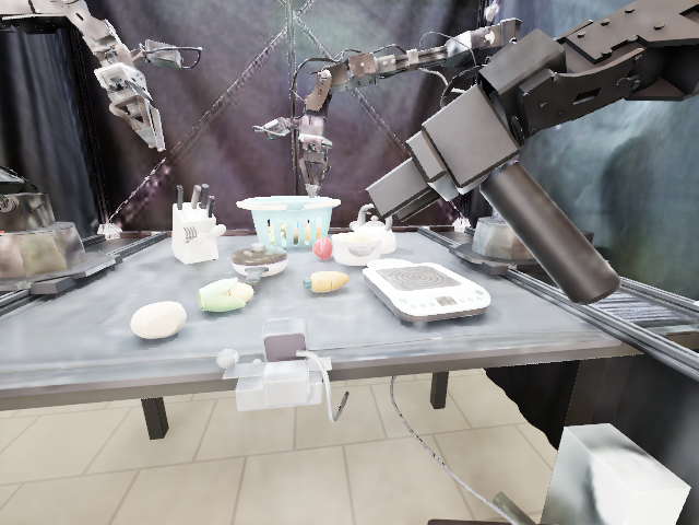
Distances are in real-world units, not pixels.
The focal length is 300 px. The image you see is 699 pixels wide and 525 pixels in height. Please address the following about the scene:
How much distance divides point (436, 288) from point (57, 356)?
0.484m

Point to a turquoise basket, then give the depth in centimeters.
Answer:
[261,208], 75.4 centimeters

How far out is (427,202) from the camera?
0.764 feet

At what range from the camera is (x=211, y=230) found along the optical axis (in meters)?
0.695

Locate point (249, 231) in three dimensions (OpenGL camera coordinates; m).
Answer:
(-0.334, 0.104, -1.010)

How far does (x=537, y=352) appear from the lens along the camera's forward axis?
374 mm

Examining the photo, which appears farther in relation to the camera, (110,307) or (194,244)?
(194,244)

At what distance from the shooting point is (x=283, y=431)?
1175 mm

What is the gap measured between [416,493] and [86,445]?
1.186 meters

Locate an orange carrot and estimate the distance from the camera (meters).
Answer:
(321, 278), 0.510 meters

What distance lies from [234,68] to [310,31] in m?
0.252

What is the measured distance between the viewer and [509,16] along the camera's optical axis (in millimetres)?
843

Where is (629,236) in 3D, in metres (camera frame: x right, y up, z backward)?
(0.562, 0.051, -0.607)

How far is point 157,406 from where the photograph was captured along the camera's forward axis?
3.618 feet

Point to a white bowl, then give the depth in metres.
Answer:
[370,249], 0.650 metres

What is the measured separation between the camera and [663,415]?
0.552 metres

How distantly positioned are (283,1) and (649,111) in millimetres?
934

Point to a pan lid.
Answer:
(255, 254)

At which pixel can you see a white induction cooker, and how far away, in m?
[422,296], 0.434 m

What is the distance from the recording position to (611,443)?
43.6 cm

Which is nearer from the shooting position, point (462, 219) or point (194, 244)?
point (194, 244)

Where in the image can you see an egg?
(149, 316)

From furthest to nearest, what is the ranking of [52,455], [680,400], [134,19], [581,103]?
[52,455], [134,19], [680,400], [581,103]
